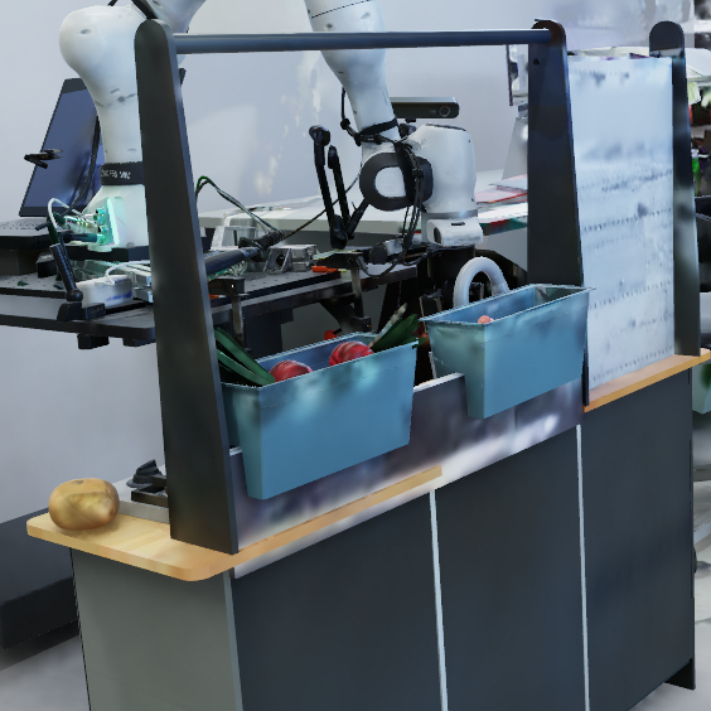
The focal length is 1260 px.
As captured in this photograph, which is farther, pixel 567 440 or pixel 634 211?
pixel 634 211

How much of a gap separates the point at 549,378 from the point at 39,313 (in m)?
0.802

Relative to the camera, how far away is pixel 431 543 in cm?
153.1

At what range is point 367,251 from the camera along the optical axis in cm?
226.4

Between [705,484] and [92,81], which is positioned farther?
[705,484]

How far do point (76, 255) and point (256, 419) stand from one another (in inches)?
40.12

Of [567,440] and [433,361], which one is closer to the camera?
[433,361]

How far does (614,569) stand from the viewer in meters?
1.881

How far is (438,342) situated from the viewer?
1538 mm

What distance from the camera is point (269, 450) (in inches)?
49.06

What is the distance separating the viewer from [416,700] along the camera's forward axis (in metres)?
1.533

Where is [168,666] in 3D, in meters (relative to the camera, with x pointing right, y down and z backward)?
(-0.202, 0.336, -1.361)

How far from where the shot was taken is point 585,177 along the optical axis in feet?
5.800

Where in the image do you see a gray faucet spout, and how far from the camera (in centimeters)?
(462,291), 163.2 centimeters

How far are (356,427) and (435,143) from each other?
2.223 ft

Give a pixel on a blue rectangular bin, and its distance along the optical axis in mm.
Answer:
[551,342], 1611 mm

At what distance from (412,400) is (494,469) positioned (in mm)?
216

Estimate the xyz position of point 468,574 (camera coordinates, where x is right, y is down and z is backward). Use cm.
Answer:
(14.3, 27.7, -159.4)

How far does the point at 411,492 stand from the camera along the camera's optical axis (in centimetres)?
147.5
